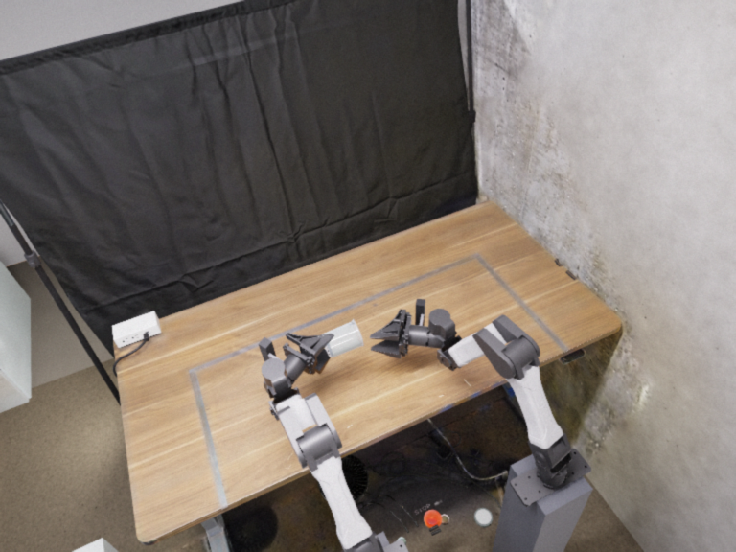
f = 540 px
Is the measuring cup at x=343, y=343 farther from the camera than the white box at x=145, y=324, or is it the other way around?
I'd go with the white box.
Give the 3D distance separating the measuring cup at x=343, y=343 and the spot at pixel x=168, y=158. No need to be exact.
My estimate is 0.8 metres.
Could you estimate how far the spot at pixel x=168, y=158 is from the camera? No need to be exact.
1.7 metres from the camera.
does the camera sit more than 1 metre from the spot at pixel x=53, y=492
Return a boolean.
true
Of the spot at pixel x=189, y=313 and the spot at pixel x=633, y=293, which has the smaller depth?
Pretty sure it's the spot at pixel x=633, y=293.
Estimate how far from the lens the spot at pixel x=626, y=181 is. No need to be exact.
1.5 metres or so.
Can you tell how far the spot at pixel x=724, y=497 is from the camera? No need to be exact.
Roughly 1.5 metres from the viewpoint.
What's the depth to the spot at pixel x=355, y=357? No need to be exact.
Approximately 1.7 metres.
